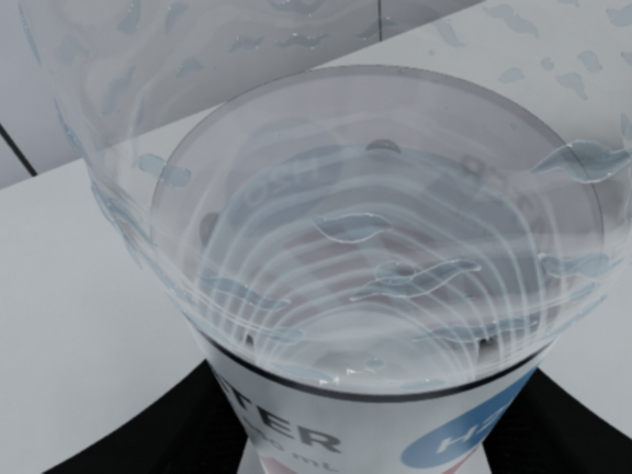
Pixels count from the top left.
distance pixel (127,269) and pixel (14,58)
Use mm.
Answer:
195mm
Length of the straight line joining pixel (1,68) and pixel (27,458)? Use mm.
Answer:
289mm
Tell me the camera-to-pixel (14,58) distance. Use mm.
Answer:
383mm
